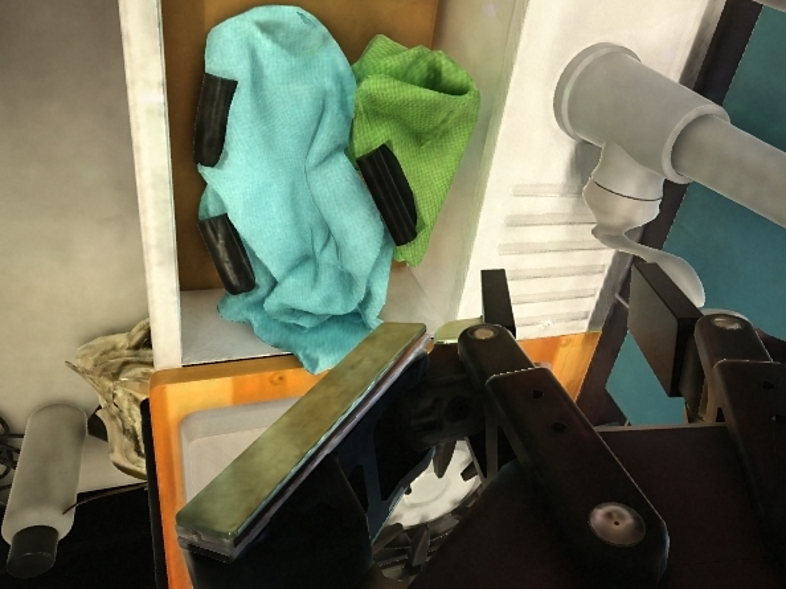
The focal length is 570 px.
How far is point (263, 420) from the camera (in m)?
0.309
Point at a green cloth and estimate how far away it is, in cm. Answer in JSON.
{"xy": [417, 103], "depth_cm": 26.2}
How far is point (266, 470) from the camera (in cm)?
8.0
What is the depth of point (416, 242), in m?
0.299
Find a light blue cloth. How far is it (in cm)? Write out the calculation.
Location: (331, 248)
Edge pixels: (243, 12), (326, 370)
Apparent size = √((326 − 243)² + (370 − 12)²) = 367 px
Physical size ≈ 18.7 cm
Distance from the camera = focal length × physical size ÷ apparent size = 570 × 18.7 ÷ 367 = 29.0 cm
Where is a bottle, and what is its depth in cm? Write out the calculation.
Location: (27, 514)
Edge pixels: (24, 577), (67, 403)
Apparent size = √((67 − 24)² + (577 − 403)²) = 179 px
Physical size ≈ 25.2 cm
Distance from the camera = focal length × physical size ÷ apparent size = 570 × 25.2 ÷ 179 = 80.2 cm
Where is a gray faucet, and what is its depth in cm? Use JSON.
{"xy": [733, 151], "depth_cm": 21.1}
